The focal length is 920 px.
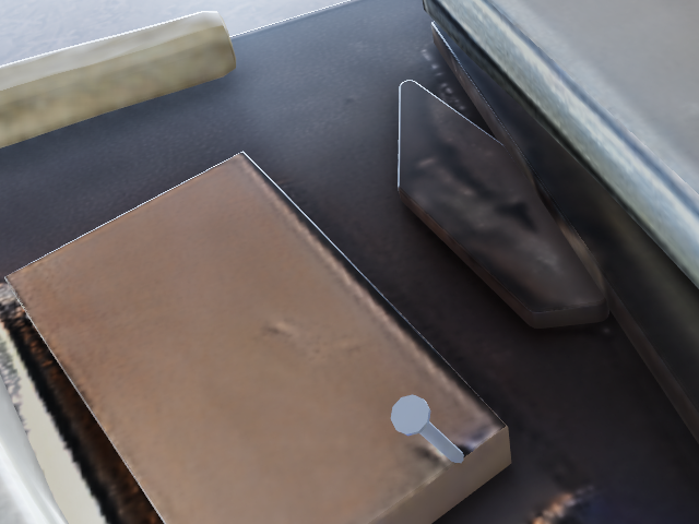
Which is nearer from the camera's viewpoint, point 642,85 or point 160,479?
point 160,479

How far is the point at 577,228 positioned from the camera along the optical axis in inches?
8.89

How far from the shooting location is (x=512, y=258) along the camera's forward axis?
234 millimetres

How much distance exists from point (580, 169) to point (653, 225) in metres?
0.03

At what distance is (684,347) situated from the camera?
0.19m

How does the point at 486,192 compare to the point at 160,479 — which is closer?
the point at 160,479

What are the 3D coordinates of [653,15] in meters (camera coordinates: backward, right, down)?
(-0.241, 0.079, -0.064)

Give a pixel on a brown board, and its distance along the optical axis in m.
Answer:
(208, 288), 0.233 m

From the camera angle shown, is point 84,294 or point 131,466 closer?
point 131,466

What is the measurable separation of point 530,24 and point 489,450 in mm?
121

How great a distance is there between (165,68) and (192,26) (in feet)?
0.06

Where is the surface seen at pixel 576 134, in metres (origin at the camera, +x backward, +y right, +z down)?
(-0.239, 0.059, -0.033)

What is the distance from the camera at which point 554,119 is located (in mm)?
249

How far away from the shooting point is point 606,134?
0.22m

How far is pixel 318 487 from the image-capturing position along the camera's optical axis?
0.19 meters

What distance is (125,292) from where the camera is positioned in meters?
0.24

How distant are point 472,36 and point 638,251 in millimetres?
101

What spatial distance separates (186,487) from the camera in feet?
0.63
